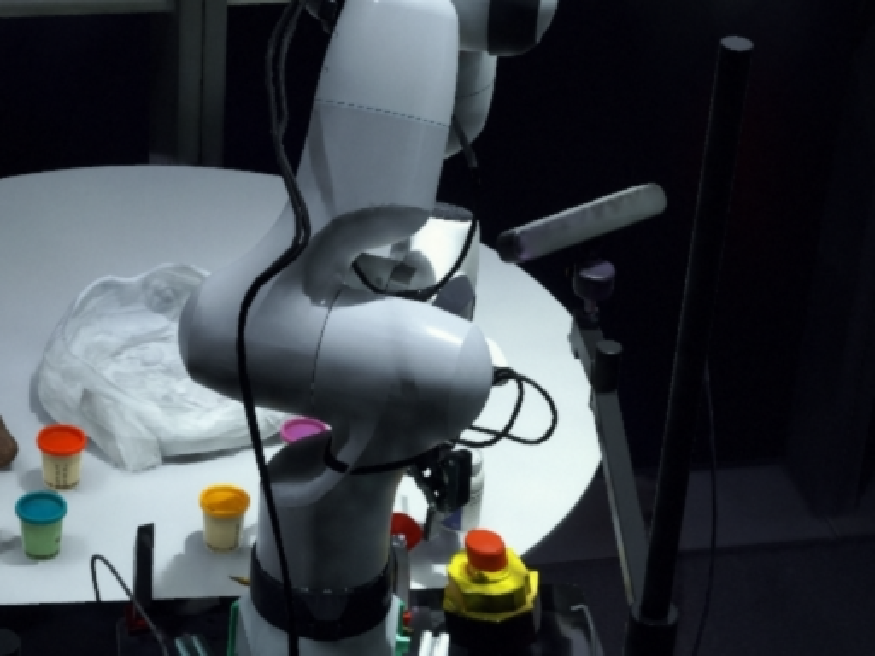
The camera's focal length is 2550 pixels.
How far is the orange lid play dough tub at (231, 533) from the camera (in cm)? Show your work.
True size ≈ 4.0 cm
Opposite edges: (203, 531), (242, 533)
Size in the image = √((242 − 203)² + (533 − 531)²) = 39 px
Distance = focal length × true size ÷ size in the image = 2550 × 4.0 ÷ 39 = 261.5 cm
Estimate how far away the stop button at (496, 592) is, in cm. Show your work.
True size ≈ 8.7 cm
Opposite edges: (444, 592), (538, 592)
Size in the image = 538 − 444 = 94 px
Distance = focal length × true size ÷ size in the image = 2550 × 8.7 ÷ 94 = 236.0 cm
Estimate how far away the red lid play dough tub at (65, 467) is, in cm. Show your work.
True size ≈ 3.8 cm
Opposite edges: (43, 471), (80, 470)
Size in the image = √((80 − 43)² + (471 − 470)²) = 37 px
Distance = focal length × true size ÷ size in the image = 2550 × 3.8 ÷ 37 = 261.9 cm
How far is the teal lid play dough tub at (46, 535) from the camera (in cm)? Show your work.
True size ≈ 3.8 cm
Opposite edges: (22, 540), (61, 540)
Size in the image = 61 − 22 = 39 px
Distance = focal length × true size ÷ size in the image = 2550 × 3.8 ÷ 39 = 248.5 cm
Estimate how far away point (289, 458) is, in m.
2.079
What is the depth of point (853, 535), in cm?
396.0
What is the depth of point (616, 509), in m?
2.103
